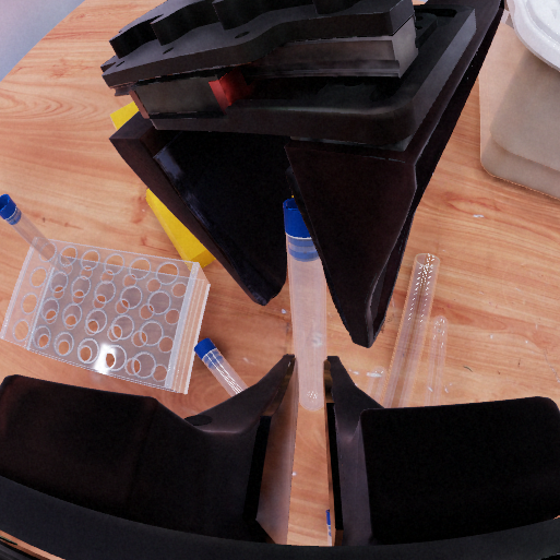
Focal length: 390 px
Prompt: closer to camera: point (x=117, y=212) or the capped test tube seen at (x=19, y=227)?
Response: capped test tube seen at (x=19, y=227)

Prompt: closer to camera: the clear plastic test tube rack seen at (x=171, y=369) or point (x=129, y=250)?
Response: clear plastic test tube rack seen at (x=171, y=369)

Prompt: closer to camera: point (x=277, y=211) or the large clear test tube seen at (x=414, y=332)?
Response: point (x=277, y=211)

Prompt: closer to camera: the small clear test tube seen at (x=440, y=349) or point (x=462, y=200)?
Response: small clear test tube seen at (x=440, y=349)

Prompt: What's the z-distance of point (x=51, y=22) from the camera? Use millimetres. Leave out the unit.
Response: 458

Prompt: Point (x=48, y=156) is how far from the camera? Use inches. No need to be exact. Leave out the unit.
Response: 12

